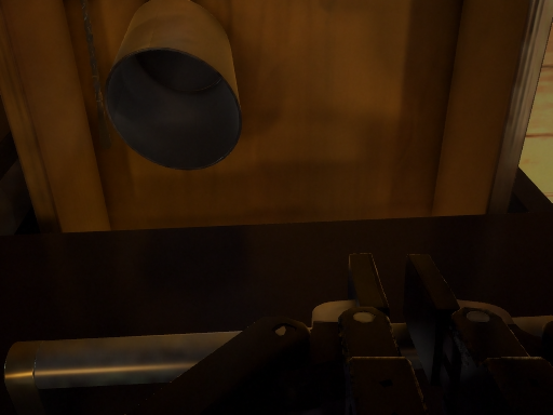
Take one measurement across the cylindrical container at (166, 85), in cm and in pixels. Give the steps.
Real size ≈ 6.8 cm
Opposite edges: (103, 96), (235, 75)
Apparent size = √((235 - 103)² + (96 - 75)²) = 134 px
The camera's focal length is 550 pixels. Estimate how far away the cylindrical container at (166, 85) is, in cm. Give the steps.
Depth = focal length × real size / apparent size = 550 × 6.8 / 134 = 27.9 cm
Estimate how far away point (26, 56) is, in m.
0.270
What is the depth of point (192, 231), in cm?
27.3
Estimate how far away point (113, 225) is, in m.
0.410
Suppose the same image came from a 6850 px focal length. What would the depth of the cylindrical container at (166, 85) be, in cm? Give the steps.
Depth = focal length × real size / apparent size = 6850 × 6.8 / 134 = 347.6 cm
